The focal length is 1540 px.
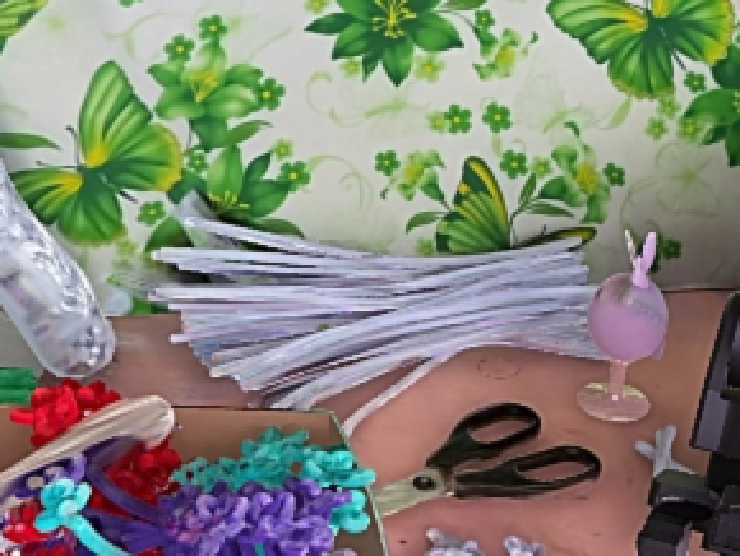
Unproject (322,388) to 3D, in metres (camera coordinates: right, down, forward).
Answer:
(-0.033, 0.078, 1.079)

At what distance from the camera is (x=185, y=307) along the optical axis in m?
1.117

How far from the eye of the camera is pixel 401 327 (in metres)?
1.113

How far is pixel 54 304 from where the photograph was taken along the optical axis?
3.453 ft

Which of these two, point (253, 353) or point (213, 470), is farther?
point (253, 353)

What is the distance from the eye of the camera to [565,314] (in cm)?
115.7

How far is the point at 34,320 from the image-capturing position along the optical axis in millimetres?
1058

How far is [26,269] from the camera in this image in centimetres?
104.1

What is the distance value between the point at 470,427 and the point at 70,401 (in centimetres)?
34.7

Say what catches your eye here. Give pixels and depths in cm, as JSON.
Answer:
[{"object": "round purple ornament", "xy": [634, 317], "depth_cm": 104.8}]

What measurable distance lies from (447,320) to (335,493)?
17.51 inches

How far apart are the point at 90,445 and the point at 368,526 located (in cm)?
14.3

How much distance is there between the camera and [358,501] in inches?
29.39

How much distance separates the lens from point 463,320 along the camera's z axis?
112.7cm

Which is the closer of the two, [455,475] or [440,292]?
[455,475]

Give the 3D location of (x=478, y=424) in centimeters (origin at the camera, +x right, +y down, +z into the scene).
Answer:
(7.4, 10.0, 106.1)

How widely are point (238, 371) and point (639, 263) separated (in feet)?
0.907

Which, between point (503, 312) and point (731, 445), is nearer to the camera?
point (731, 445)
